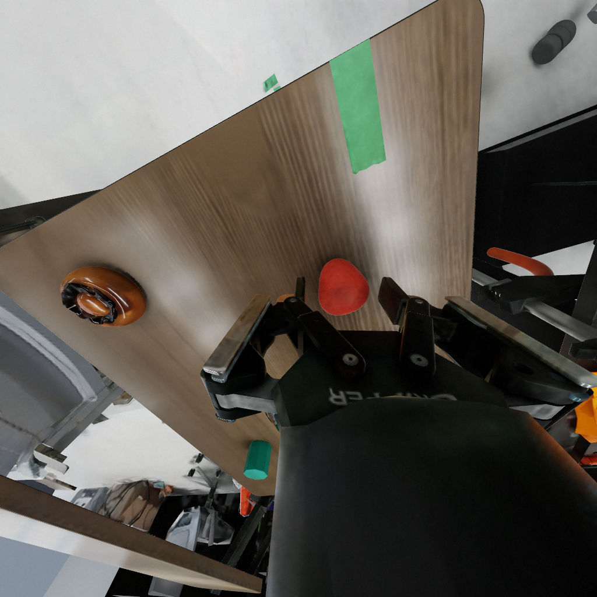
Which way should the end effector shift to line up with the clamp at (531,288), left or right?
Right!
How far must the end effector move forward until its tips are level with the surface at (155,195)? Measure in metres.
It's 0.014 metres.
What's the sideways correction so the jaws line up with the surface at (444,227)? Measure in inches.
From here, 3.1 inches to the right.
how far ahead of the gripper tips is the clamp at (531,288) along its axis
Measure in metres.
0.070 metres forward.
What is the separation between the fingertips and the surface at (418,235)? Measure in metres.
About 0.073 metres from the surface at (418,235).
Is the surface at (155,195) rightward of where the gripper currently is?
no
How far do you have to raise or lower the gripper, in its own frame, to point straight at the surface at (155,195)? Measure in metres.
It's 0.068 metres up in the gripper's frame.
